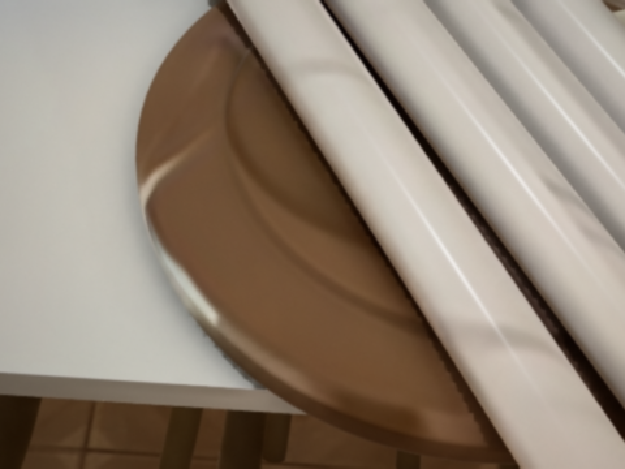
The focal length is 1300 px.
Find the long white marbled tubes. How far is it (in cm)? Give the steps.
Pixel: (322, 73)
Endpoints: (392, 264), (465, 213)
Apparent span = sqrt((465 - 392)^2 + (264 - 213)^2) = 89 px
True span: about 3.7 cm
Depth = focal length * true span / apparent span = 1300 * 3.7 / 89 = 54.0 cm
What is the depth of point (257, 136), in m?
0.594
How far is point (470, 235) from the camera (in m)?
0.524
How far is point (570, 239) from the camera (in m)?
0.526
